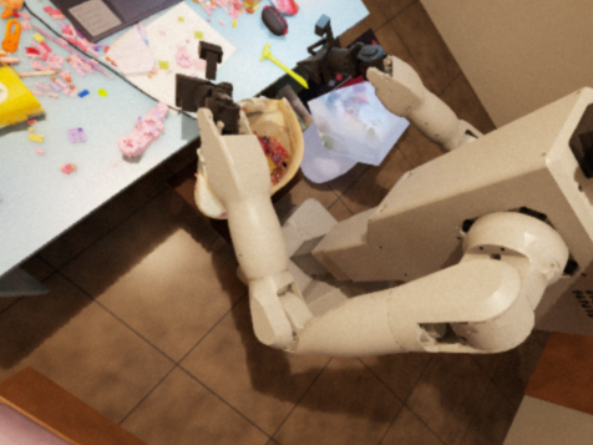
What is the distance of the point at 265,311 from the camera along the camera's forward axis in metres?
0.651

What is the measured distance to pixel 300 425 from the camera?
159.1cm

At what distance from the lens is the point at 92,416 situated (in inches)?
50.44

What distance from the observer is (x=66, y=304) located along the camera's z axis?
55.28 inches

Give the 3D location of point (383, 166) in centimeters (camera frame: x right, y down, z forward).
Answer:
(58.9, -34.3, 208.1)

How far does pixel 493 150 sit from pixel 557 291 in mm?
268

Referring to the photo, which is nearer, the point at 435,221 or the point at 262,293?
the point at 435,221

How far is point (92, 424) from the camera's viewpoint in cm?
123.0

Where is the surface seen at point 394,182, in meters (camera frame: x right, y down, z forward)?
(0.671, -0.243, 2.091)

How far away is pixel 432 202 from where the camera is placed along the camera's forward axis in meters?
0.556

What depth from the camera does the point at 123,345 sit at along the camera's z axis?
4.696ft

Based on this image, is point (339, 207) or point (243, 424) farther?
point (339, 207)

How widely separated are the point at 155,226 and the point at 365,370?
1352mm

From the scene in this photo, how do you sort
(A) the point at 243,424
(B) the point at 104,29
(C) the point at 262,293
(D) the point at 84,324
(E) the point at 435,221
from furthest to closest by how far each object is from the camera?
(A) the point at 243,424 → (D) the point at 84,324 → (B) the point at 104,29 → (C) the point at 262,293 → (E) the point at 435,221

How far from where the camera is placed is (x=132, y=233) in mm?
1533

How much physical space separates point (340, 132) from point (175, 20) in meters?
0.726

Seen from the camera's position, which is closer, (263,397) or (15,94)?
(15,94)

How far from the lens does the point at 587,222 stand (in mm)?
381

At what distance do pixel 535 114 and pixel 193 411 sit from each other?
5.423ft

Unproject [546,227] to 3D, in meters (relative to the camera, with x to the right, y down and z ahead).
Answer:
(0.370, 0.009, 0.423)

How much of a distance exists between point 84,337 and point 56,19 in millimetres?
1098

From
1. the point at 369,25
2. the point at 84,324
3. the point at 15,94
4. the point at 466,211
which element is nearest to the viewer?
the point at 466,211

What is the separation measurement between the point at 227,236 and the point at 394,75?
717 millimetres
